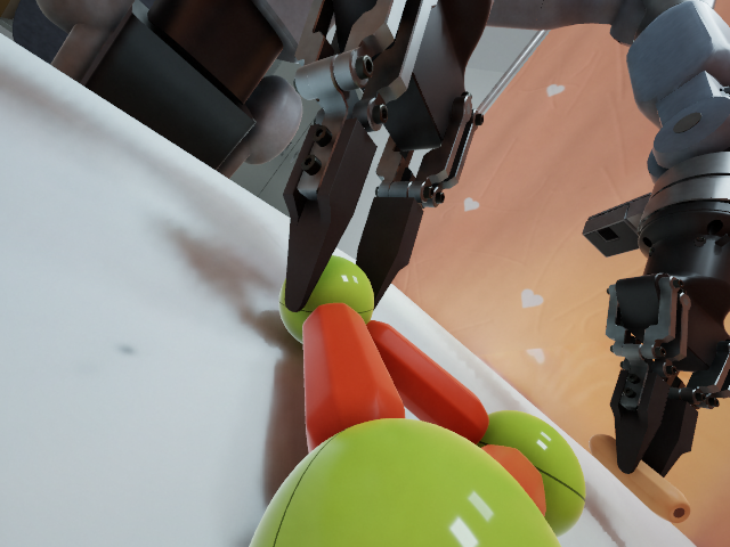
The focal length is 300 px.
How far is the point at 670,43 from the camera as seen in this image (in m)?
0.323

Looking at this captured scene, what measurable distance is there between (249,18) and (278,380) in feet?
1.454

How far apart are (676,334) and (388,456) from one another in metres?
0.247

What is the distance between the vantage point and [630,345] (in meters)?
0.192

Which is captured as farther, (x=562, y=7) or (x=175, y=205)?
(x=562, y=7)

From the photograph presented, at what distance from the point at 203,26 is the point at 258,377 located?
1.406ft

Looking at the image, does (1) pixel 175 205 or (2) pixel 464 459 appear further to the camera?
(1) pixel 175 205

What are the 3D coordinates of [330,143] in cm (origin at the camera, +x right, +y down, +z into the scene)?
(-1.1, -4.0, 9.0)

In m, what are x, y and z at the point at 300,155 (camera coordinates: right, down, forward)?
(-0.021, -0.038, 0.096)

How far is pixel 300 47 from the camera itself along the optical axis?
9.8 centimetres

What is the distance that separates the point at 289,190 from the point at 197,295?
4.3 centimetres

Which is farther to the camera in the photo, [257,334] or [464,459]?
[257,334]

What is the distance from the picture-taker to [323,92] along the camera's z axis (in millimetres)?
89

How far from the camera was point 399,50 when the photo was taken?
0.296ft

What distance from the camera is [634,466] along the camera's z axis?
16.8 cm

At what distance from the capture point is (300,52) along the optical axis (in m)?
0.097

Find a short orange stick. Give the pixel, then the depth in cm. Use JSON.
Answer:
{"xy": [664, 503], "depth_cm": 15.2}

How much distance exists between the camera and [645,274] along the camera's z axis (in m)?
0.232
